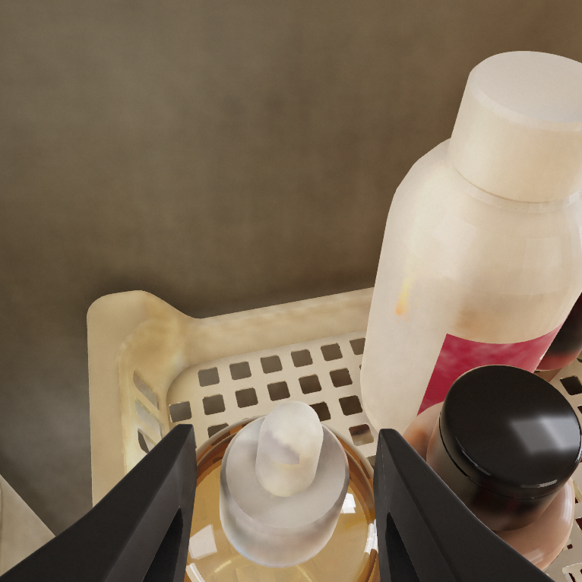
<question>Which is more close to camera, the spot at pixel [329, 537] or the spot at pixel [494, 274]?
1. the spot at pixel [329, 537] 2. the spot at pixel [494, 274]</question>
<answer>1</answer>
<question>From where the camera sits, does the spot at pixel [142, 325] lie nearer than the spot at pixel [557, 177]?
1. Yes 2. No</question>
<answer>2</answer>
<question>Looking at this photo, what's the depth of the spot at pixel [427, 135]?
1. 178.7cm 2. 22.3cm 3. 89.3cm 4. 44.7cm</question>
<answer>2</answer>
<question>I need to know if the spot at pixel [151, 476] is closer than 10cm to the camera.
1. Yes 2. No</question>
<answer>1</answer>
